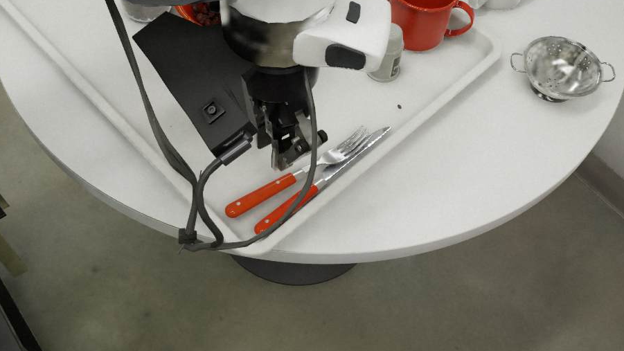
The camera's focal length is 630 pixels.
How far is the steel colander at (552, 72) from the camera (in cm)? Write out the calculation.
Actual size: about 8.6 cm
Endpoints: (530, 86), (590, 49)
Apparent size = sqrt((590 - 530)^2 + (86 - 49)^2) = 70 px
Distance = focal length * actual size / apparent size = 630 * 8.6 / 70 = 77.4 cm
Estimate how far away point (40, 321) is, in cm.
132.7
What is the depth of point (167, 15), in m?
0.494
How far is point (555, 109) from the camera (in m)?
0.796
